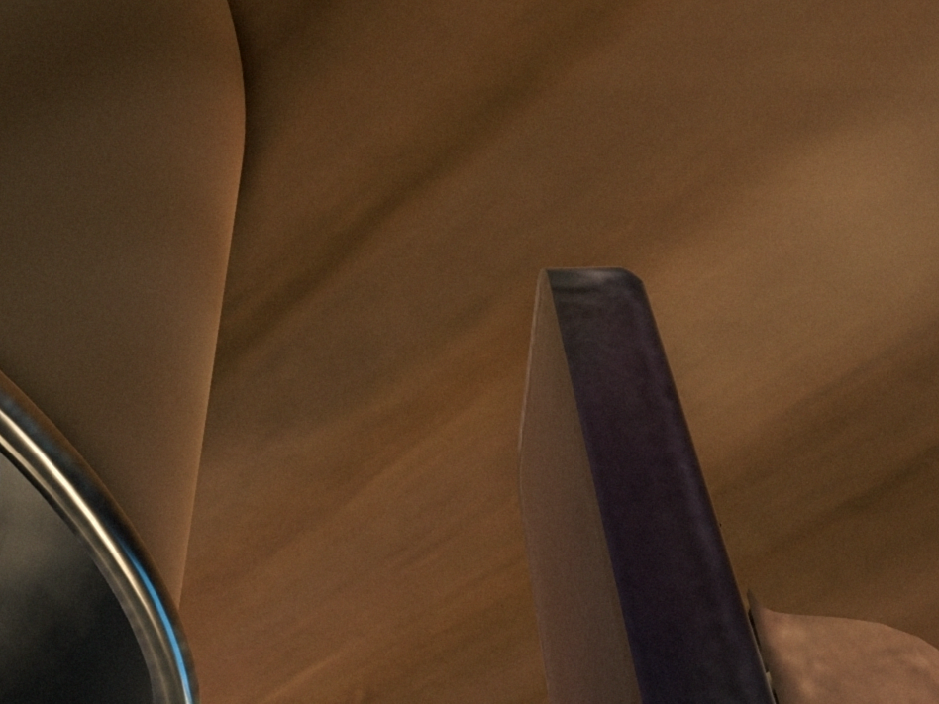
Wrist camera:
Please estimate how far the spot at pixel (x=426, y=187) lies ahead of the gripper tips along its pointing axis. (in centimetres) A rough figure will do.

4 centimetres.

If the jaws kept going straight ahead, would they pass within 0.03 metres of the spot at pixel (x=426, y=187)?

Yes.

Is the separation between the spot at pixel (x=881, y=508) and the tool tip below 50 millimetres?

No.

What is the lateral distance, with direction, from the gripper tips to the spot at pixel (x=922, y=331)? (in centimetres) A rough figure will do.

Right by 7 centimetres.

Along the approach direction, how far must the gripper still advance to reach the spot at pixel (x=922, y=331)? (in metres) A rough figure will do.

0.04 metres.

